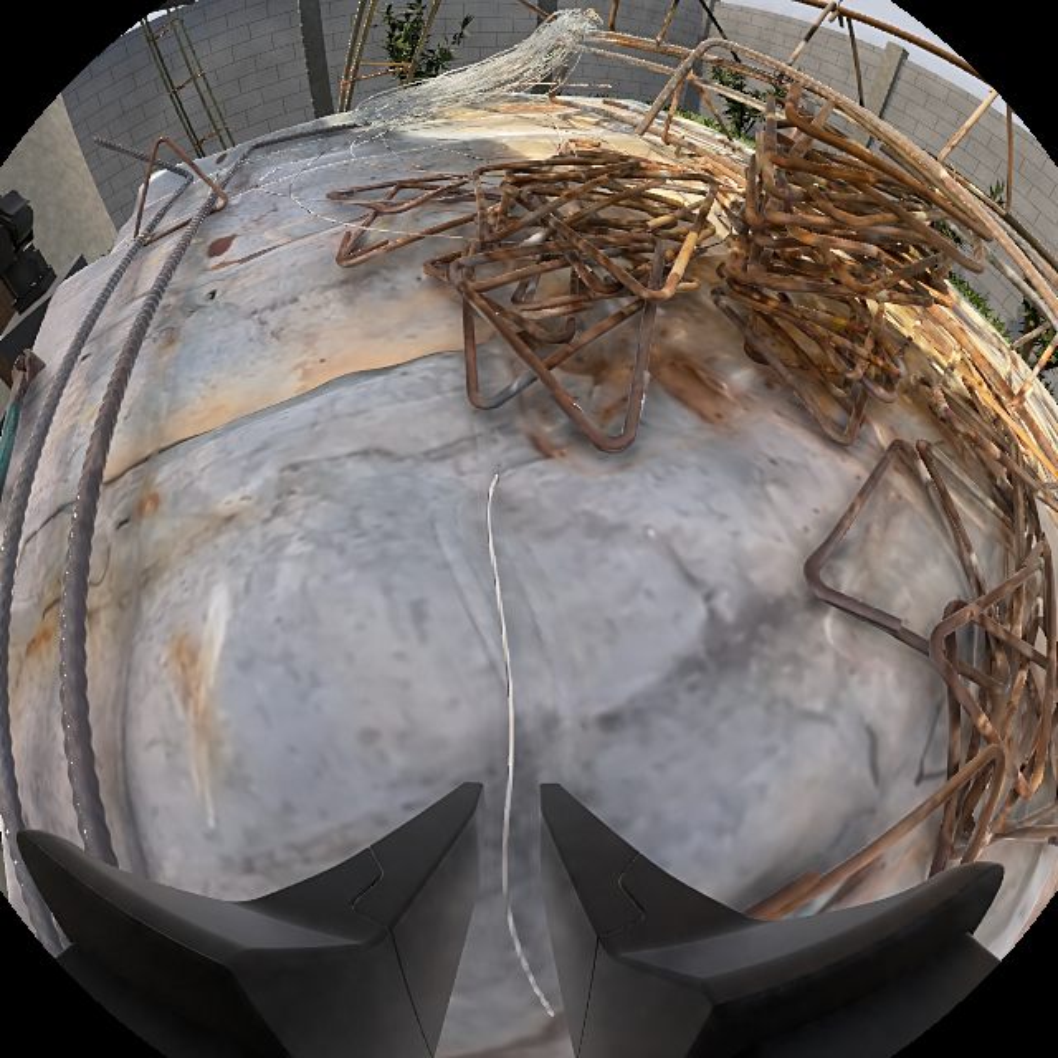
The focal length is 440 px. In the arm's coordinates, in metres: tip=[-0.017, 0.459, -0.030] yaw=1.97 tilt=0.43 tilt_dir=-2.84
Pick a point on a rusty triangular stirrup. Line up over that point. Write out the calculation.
Rusty triangular stirrup: at (566, 407)
Spot straight below the gripper: (511, 791)
Error right in the picture ≈ 0.019 m
Error up in the picture ≈ 0.130 m
Picture right, in the arm's axes = (cos(yaw), sin(yaw)) = (cos(1.97), sin(1.97)) = (-0.389, 0.921)
Picture up, in the arm's axes = (-sin(yaw), cos(yaw)) = (-0.921, -0.389)
Move = error right × picture right + error up × picture up = 0.019 × (-0.389, 0.921) + 0.130 × (-0.921, -0.389) = (-0.127, -0.033) m
New position = tip + move = (-0.017, 0.459) + (-0.127, -0.033) = (-0.144, 0.426) m
Distance to move = √((-0.127)² + (-0.033)²) = 0.131 m
Lined up to begin with (within 0.02 m)? 0.131 ≥ 0.02, so no
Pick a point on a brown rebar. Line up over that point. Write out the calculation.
Brown rebar: at (93, 485)
Spot straight below the gripper: (511, 791)
Error right in the picture ≈ -0.172 m
Error up in the picture ≈ 0.083 m
Picture right, in the arm's axes = (cos(yaw), sin(yaw)) = (cos(1.97), sin(1.97)) = (-0.389, 0.921)
Picture up, in the arm's axes = (-sin(yaw), cos(yaw)) = (-0.921, -0.389)
Move = error right × picture right + error up × picture up = -0.172 × (-0.389, 0.921) + 0.083 × (-0.921, -0.389) = (-0.010, -0.191) m
New position = tip + move = (-0.017, 0.459) + (-0.010, -0.191) = (-0.027, 0.268) m
Distance to move = √((-0.010)² + (-0.191)²) = 0.191 m
Lined up to begin with (within 0.02 m)? 0.191 ≥ 0.02, so no
